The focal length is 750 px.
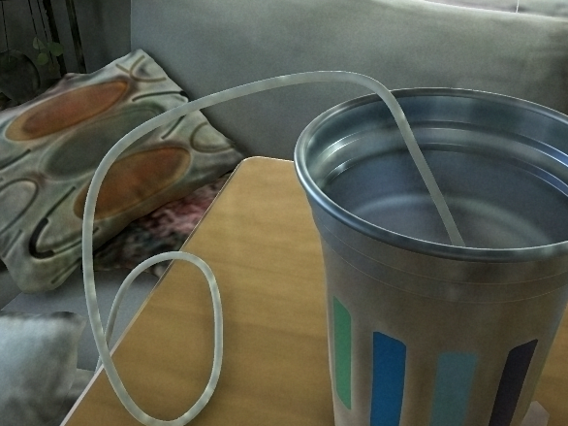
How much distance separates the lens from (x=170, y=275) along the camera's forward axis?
0.37 meters

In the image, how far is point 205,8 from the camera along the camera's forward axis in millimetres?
1338

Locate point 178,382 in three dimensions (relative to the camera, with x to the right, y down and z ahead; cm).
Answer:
(-4.3, 7.0, 30.8)

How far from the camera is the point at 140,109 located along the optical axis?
1296mm

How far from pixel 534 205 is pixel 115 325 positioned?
905 mm

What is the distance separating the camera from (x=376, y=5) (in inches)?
48.64

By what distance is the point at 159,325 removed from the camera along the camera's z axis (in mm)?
337

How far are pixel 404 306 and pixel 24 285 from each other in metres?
0.99

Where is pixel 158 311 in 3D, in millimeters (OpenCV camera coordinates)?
(-58, 46, 345)

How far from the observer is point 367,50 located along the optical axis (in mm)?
1236

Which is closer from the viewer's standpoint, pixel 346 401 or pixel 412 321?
pixel 412 321

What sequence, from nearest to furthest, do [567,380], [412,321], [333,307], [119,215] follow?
[412,321] < [333,307] < [567,380] < [119,215]

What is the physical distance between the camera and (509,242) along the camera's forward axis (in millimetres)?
264

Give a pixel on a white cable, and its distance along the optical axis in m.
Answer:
(348, 78), 0.249 m

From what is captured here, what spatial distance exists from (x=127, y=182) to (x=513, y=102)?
1.01m

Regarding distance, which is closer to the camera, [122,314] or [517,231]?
[517,231]

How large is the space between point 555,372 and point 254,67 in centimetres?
107.0

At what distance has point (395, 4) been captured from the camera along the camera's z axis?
1.23 metres
